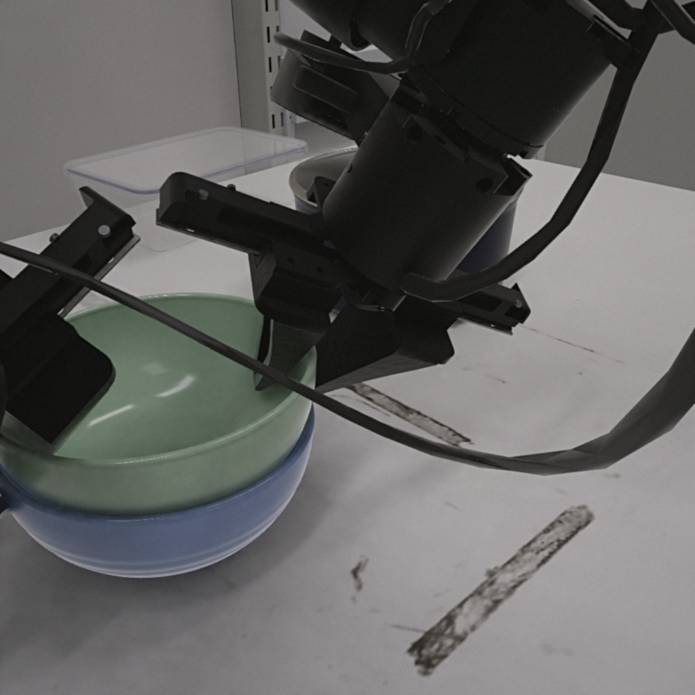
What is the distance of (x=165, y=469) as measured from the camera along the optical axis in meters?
0.229

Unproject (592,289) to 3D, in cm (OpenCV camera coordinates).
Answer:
(19.0, -4.5, 53.4)

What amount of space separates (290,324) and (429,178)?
2.91 inches

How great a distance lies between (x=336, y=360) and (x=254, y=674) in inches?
5.20

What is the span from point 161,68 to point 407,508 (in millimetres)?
1077

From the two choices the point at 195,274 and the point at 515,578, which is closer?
the point at 515,578

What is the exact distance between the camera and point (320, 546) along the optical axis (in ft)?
1.009

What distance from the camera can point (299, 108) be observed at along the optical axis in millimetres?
283

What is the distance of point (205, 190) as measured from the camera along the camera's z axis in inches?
9.50

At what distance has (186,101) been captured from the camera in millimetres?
1241

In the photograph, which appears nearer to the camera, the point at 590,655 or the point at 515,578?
the point at 590,655

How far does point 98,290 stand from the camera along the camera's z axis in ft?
0.630

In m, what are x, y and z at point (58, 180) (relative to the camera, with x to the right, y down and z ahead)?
(-0.469, -0.272, 1.120)

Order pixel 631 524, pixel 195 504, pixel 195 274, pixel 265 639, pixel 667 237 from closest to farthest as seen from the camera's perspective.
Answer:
pixel 195 504 < pixel 265 639 < pixel 631 524 < pixel 195 274 < pixel 667 237

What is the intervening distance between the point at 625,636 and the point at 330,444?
0.167 metres

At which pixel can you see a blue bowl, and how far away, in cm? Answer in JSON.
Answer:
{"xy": [262, 505], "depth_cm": 26.3}

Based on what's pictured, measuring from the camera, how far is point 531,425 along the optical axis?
1.261 ft

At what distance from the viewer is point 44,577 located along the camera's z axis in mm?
293
